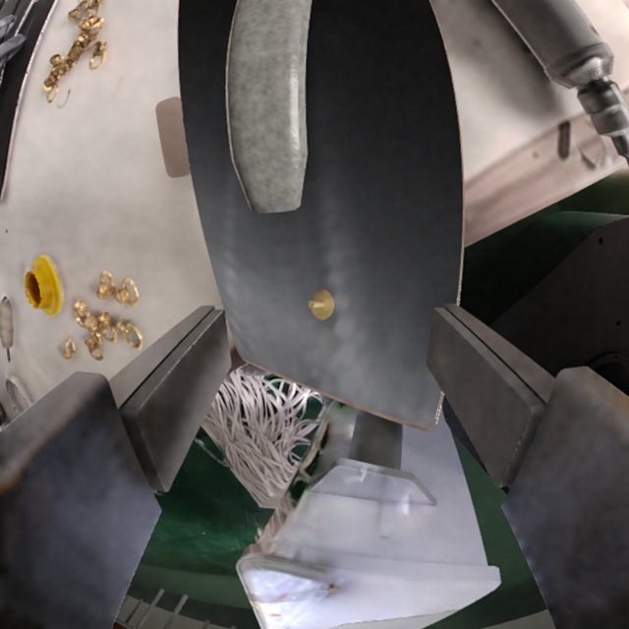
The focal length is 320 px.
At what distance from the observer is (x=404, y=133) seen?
9.7cm

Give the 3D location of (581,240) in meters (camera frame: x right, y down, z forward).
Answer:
(0.440, -0.122, 0.388)

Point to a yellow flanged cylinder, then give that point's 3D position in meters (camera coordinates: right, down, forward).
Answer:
(44, 295), at (-0.224, -0.016, 0.199)

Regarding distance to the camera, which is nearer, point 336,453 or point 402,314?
point 402,314

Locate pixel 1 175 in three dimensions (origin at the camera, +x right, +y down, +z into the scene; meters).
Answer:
(-0.323, -0.143, 0.193)

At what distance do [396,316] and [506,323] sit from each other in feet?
1.469

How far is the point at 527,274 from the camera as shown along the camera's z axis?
47.7 centimetres

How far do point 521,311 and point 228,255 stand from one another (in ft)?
1.591

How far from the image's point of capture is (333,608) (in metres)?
0.432

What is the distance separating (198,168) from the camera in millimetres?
124

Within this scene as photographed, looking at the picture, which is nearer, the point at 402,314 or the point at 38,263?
the point at 402,314

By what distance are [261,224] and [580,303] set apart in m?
0.553

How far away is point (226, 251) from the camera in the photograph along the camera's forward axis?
140 millimetres

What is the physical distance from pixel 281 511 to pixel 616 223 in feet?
2.717

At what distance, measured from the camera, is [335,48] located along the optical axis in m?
0.093

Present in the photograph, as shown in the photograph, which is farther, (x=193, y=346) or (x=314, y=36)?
(x=314, y=36)

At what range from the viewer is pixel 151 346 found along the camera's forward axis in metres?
0.059

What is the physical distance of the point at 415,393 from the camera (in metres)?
0.115
